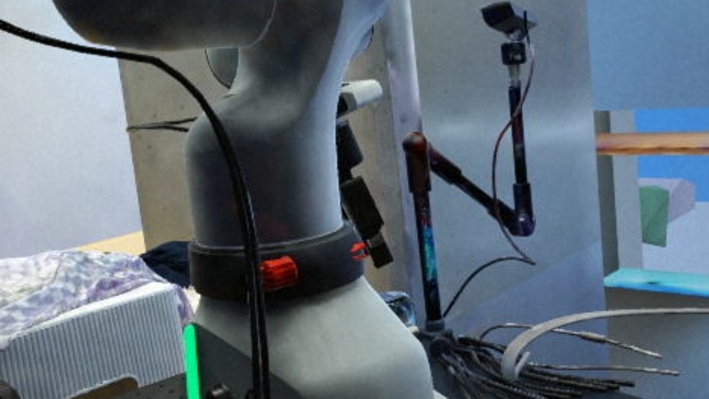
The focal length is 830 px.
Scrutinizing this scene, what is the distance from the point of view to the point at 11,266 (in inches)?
51.01

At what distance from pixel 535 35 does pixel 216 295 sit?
1.304m

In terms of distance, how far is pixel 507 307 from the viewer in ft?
5.506

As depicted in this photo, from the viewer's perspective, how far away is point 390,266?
56.28 inches

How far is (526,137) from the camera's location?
1712 millimetres

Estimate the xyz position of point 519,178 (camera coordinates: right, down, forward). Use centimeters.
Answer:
(21.0, -2.7, 103.8)

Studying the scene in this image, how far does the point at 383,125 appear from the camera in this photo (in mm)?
1389

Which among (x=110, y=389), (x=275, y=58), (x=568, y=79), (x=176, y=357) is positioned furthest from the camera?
(x=568, y=79)

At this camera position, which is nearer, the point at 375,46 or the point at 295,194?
the point at 295,194

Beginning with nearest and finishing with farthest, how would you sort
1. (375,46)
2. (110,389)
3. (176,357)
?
(176,357)
(110,389)
(375,46)

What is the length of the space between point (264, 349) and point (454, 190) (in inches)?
41.79

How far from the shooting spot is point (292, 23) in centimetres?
58.4

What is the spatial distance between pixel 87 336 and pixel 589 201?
4.179ft

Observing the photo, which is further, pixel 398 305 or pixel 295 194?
pixel 398 305

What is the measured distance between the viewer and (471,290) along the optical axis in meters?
1.578

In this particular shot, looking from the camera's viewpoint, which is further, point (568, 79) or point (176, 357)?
point (568, 79)

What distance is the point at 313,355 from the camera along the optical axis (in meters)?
0.543

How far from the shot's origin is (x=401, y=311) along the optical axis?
3.059 ft

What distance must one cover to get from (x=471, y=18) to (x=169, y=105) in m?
0.655

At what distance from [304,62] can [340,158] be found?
342mm

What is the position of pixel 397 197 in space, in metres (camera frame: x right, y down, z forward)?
(0.073, -0.003, 1.410)

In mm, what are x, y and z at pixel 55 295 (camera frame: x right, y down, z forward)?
(-371, 119, 1069)

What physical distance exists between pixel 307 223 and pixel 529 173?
120.8 centimetres
